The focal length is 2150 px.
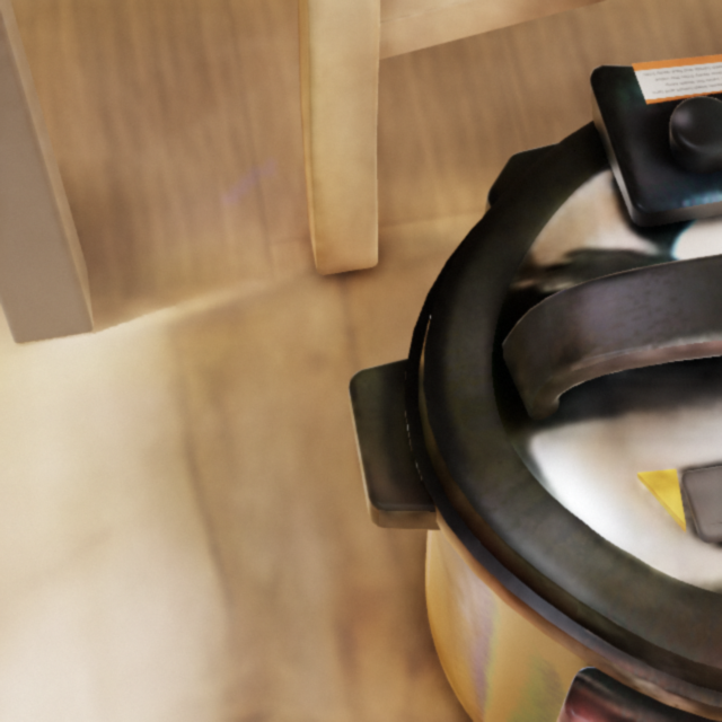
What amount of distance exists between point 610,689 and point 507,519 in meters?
0.086

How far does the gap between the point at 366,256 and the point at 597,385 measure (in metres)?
0.328

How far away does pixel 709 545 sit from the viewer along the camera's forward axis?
81.9 centimetres

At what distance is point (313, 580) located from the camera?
107.6cm

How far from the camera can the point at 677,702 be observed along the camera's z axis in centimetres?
82.3

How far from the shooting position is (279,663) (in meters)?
1.053

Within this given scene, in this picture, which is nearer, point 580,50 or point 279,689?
point 279,689

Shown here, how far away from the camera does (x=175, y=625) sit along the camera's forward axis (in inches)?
41.98

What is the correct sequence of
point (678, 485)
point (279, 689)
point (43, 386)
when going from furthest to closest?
point (43, 386), point (279, 689), point (678, 485)

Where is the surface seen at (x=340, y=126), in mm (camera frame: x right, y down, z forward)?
(-10, -115, 1052)

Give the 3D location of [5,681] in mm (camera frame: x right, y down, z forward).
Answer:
(-175, 158, 1055)

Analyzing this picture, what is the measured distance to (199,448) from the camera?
1117mm

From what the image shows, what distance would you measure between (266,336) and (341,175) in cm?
11.0

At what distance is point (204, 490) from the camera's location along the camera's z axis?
1104mm

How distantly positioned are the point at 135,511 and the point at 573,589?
1.128ft

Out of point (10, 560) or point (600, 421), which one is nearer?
point (600, 421)

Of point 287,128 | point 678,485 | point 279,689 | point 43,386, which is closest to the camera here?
point 678,485

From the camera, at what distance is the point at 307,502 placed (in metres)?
1.098

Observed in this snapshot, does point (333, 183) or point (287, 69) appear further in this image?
point (287, 69)

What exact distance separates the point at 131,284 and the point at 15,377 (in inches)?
3.23

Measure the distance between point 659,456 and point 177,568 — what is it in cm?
33.2

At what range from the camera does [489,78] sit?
1.232 metres

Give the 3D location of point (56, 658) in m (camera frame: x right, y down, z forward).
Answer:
(-0.150, 0.147, 1.060)
